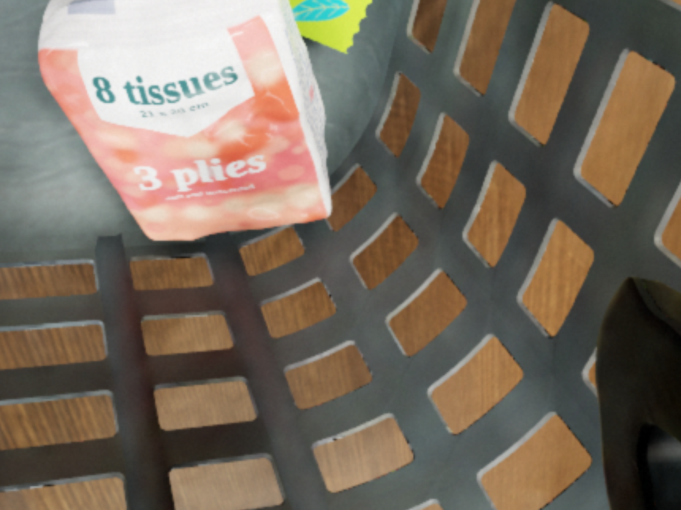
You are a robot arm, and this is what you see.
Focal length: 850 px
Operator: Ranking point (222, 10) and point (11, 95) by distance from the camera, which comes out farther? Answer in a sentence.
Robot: I think point (11, 95).
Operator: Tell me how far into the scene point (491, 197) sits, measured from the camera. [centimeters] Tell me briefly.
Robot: 32.1 cm, roughly.
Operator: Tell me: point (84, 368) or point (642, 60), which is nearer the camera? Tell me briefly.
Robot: Going with point (84, 368).
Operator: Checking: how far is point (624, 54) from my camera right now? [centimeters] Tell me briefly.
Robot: 15.2 cm from the camera.
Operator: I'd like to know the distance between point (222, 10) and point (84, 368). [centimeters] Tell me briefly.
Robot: Just about 8.8 cm.
